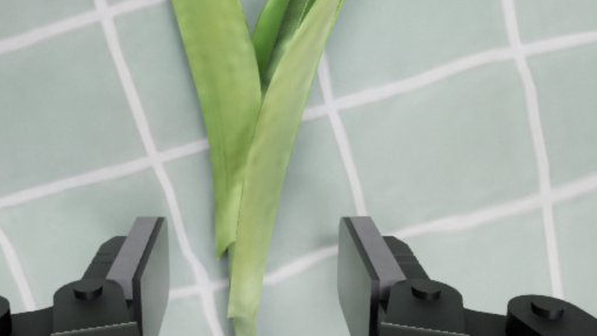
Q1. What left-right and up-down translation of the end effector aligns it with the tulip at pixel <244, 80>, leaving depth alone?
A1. left 0.2 cm / up 4.3 cm

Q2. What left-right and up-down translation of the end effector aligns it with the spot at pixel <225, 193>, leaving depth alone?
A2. left 0.7 cm / up 1.5 cm

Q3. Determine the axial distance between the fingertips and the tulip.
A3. approximately 0.5 cm

